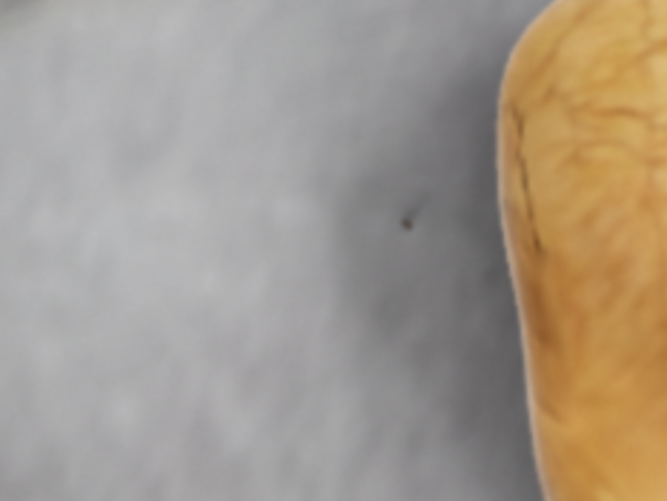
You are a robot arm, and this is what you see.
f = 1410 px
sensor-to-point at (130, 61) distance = 257 mm.
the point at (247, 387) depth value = 219 mm.
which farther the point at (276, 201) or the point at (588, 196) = The point at (276, 201).
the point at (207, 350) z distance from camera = 223 mm.
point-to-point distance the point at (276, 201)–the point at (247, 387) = 33 mm.
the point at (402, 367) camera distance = 215 mm.
